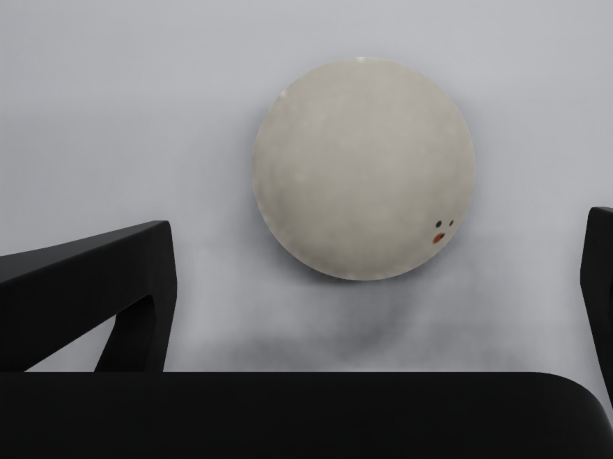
will need to grip the ball, how wide is it
Measure in centimeters. No need to be exact.
=> Approximately 4 centimeters.
how far away is the ball from the camera in this shot
Measure in centimeters. No need to be exact.
=> Approximately 12 centimeters.
